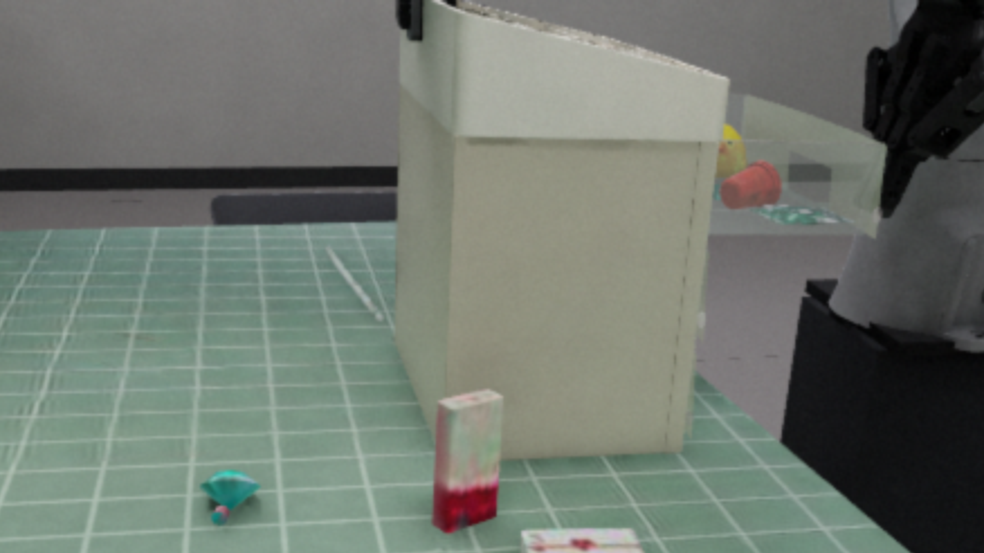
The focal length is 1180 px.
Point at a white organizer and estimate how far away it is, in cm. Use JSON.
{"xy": [587, 315], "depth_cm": 67.2}
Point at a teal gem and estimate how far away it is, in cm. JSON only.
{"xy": [239, 488], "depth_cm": 61.3}
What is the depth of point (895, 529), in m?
0.999
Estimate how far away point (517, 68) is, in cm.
60.7
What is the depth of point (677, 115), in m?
0.637
